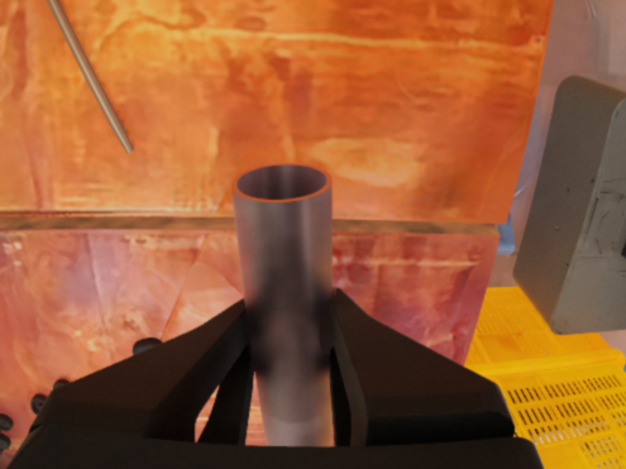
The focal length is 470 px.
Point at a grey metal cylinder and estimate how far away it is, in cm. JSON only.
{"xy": [275, 290], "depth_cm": 10.6}
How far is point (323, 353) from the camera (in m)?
0.12
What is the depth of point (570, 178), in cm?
78.5
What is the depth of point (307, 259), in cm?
10.3
